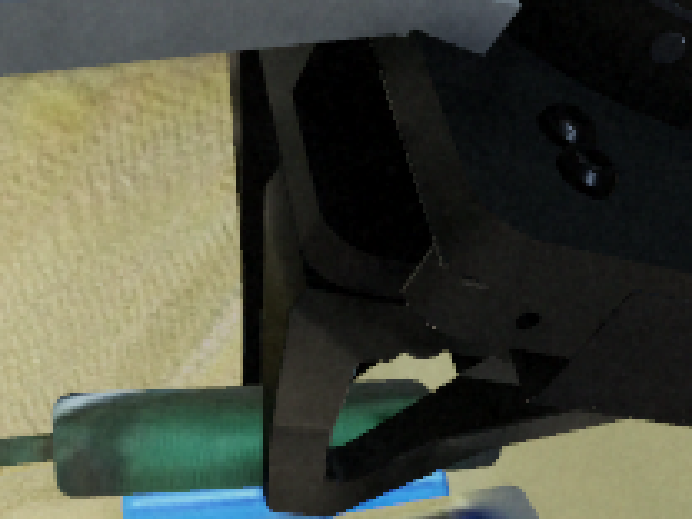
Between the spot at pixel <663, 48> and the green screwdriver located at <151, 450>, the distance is 10.6 cm.
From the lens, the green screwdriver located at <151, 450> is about 17.9 cm away.
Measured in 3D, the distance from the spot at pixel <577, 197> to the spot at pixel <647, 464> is 14.5 cm.
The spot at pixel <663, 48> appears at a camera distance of 11.1 cm.
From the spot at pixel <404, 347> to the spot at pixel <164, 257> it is 10.2 cm.
